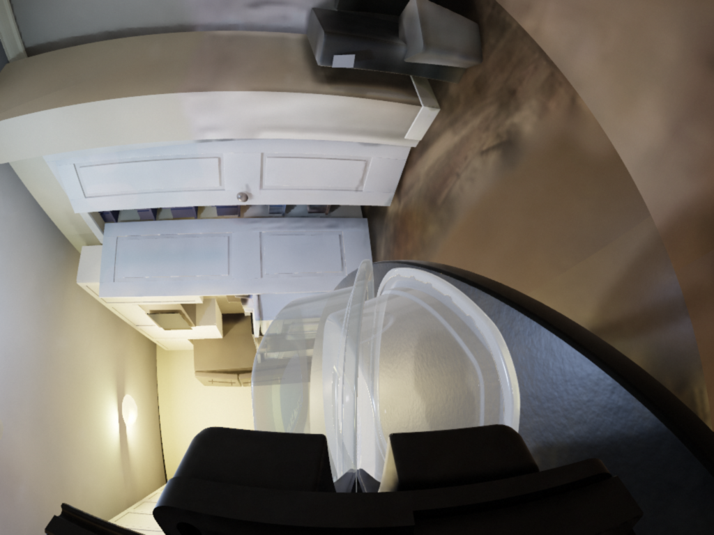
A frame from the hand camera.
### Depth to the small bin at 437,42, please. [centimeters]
108.6 centimeters

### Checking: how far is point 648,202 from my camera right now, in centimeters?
61.7 centimeters

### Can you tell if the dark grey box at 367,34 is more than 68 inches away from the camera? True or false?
False

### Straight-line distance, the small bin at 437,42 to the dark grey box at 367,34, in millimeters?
277 millimeters

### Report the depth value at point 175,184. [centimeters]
169.5 centimeters

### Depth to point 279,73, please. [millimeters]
1356 millimeters

